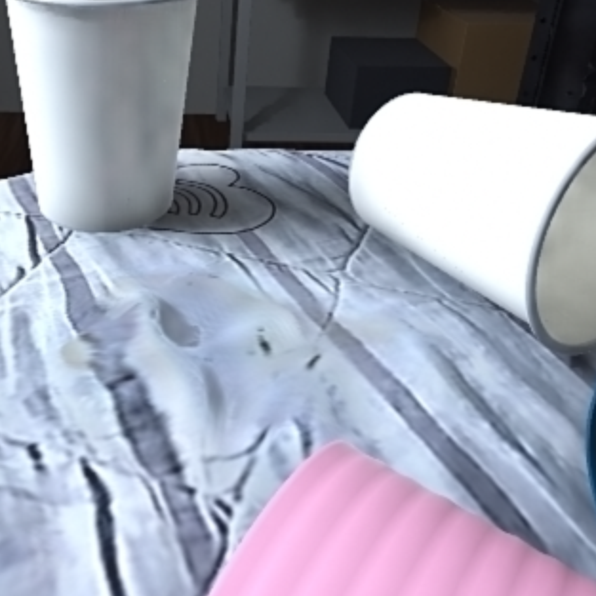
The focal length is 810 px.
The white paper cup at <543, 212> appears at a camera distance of 217 mm.
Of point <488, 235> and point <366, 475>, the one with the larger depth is point <488, 235>.
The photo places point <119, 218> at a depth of 283 mm.
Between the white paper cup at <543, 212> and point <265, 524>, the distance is 142 mm.
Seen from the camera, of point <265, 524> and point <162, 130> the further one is point <162, 130>.
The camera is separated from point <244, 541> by 101 mm.
